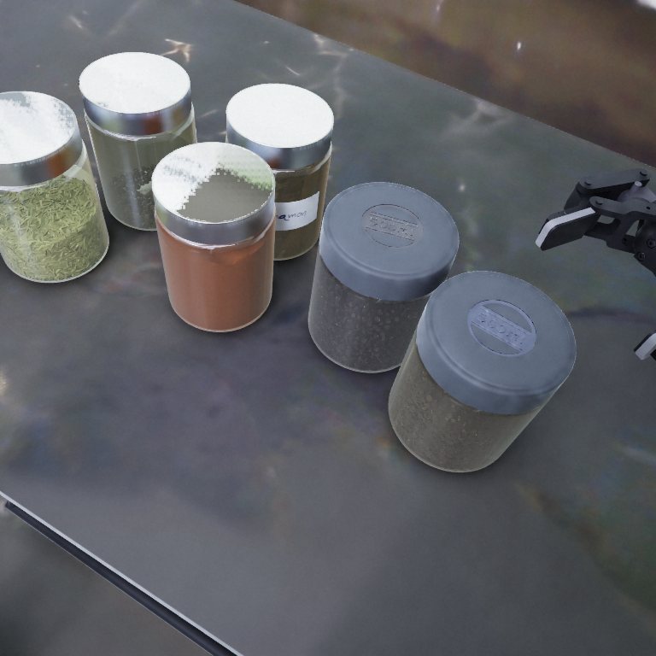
How far back from the lens is the spot at pixel x=441, y=323? Use a full sentence.
=> From the lens, the spot at pixel x=441, y=323 is about 329 millimeters away.
How far off is the jar at x=465, y=448 from whoever took this picture? Use a full sentence.
=> The depth of the jar at x=465, y=448 is 361 millimeters.
Which of the spot at pixel x=430, y=320 or the spot at pixel x=49, y=402 is the shorter distance from the camera? Use a full sentence.
=> Out of the spot at pixel x=430, y=320 and the spot at pixel x=49, y=402, closest to the camera is the spot at pixel x=430, y=320.
How far apart, point to point, are the spot at pixel x=49, y=402 and the jar at x=465, y=448? Use a full sentence.
=> The distance of the spot at pixel x=49, y=402 from the jar at x=465, y=448 is about 276 millimeters.
Is the gap between the camera and the spot at pixel x=654, y=423 smaller than 220 millimeters? True or false?
=> false
What distance separates the spot at pixel x=144, y=74 from the camera? Use a full sentence.
=> Seen from the camera, the spot at pixel x=144, y=74 lies at a depth of 428 millimeters.
